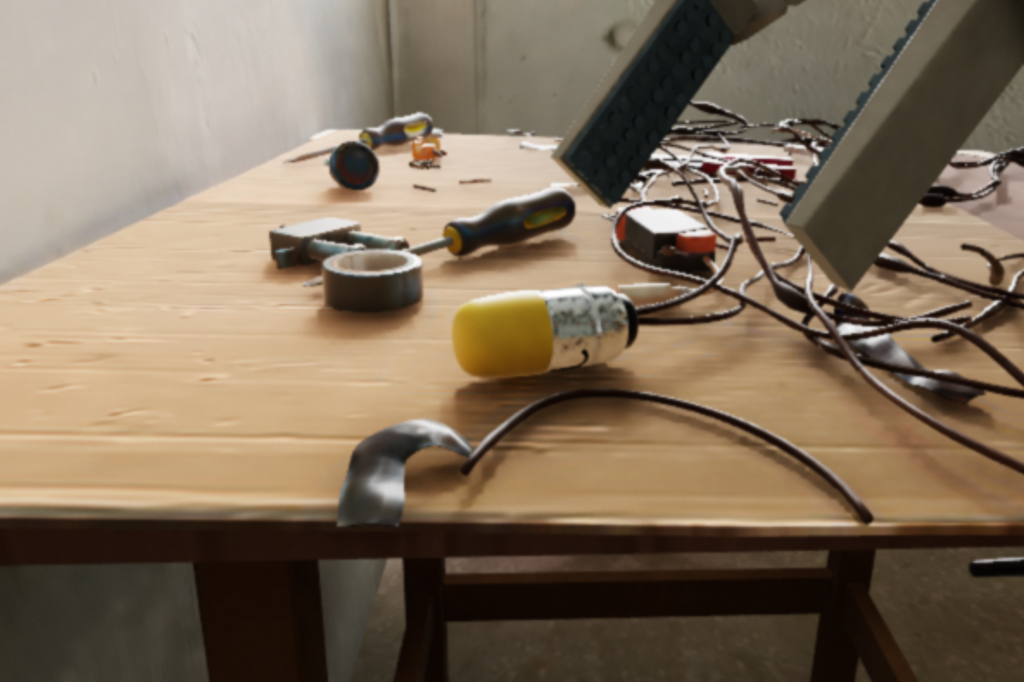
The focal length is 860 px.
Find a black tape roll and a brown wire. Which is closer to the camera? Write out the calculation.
Black tape roll: at (398, 282), depth ≈ 36.0 cm
Brown wire: at (757, 432), depth ≈ 26.4 cm
Comparison: 26.4 < 36.0
Closer: brown wire
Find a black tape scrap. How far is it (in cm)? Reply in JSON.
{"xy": [375, 501], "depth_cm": 21.8}
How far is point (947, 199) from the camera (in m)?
0.635
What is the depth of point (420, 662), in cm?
84.0
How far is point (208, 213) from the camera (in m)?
0.522
